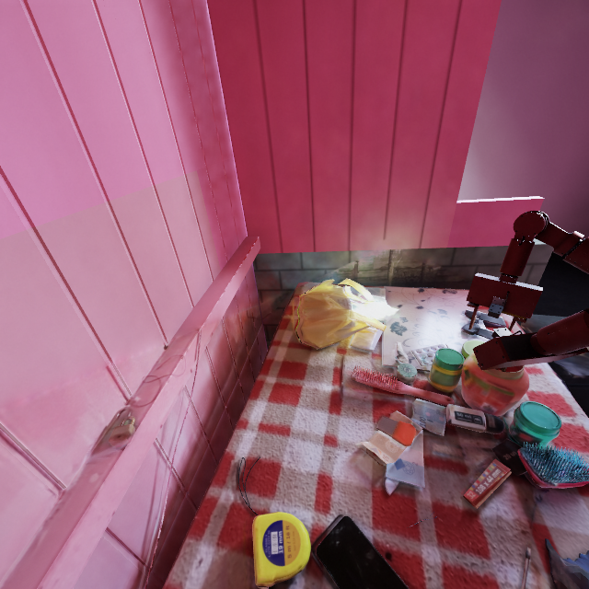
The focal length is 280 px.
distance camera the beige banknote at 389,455 It's about 54.4 centimetres away.
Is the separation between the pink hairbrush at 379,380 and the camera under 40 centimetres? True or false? False
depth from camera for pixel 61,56 Roughly 35.5 centimetres from the viewpoint.
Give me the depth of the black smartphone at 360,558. Roughly 41.8 centimetres from the viewpoint.
